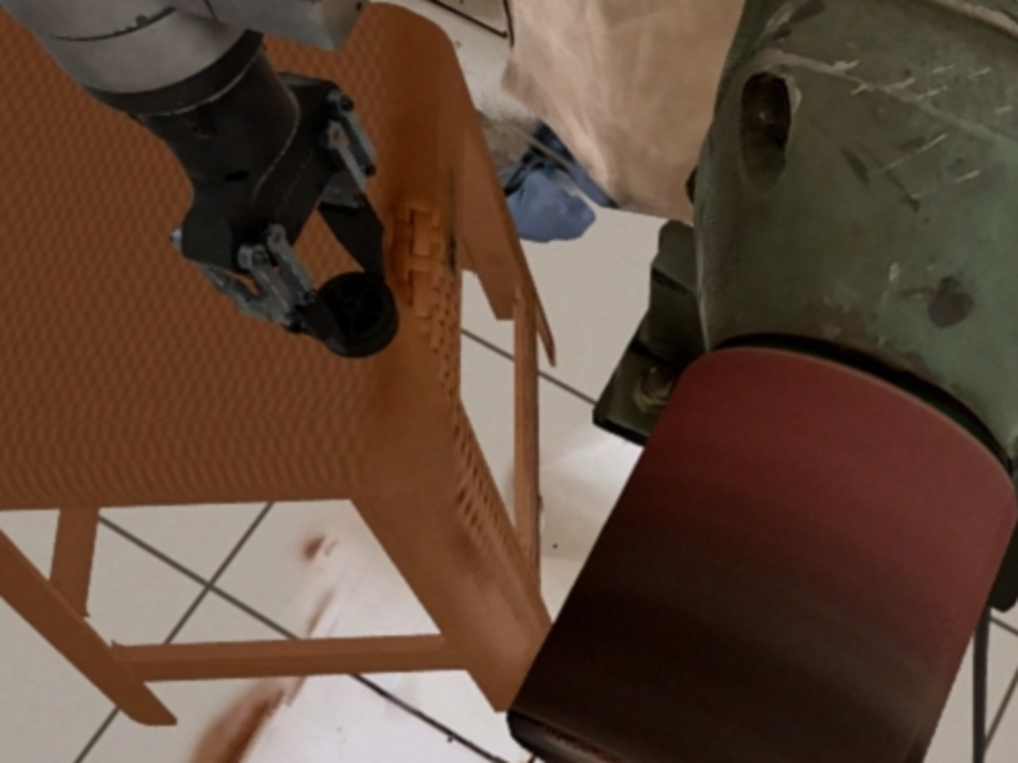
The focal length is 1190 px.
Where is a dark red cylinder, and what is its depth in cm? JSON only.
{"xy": [735, 720], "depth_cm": 20.6}
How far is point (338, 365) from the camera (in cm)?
58.3
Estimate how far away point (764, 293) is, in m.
0.245
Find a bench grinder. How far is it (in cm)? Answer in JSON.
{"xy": [967, 233], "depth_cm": 22.8}
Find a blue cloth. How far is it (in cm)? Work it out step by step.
Location: (535, 214)
Endpoints: (513, 181), (572, 240)
Span in the image = √((572 - 513)² + (240 - 181)²) = 83 px
True span ≈ 8.4 cm
Distance from the camera = focal length · true span / span in the image = 1190 · 8.4 / 83 = 120.4 cm
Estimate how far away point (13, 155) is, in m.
0.626
